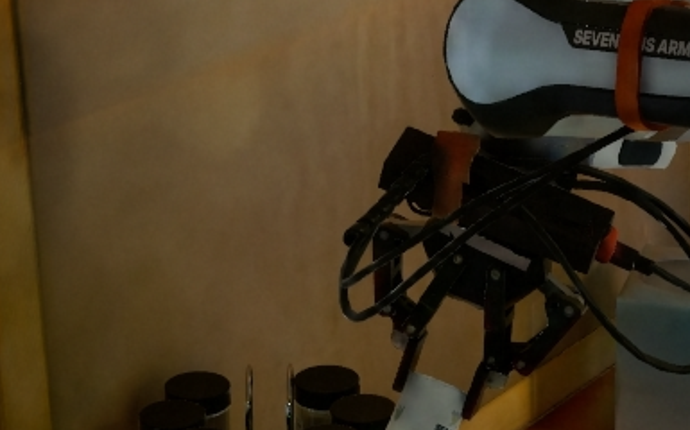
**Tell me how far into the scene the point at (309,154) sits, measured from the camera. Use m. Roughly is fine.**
around 2.4 metres

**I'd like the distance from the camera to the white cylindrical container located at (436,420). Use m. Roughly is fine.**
around 2.1 metres

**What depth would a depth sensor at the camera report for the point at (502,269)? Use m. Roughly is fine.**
around 2.1 metres

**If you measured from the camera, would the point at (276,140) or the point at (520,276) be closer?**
the point at (520,276)

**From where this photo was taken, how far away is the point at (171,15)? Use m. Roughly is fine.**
around 2.3 metres

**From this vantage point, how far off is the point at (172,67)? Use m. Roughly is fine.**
around 2.3 metres

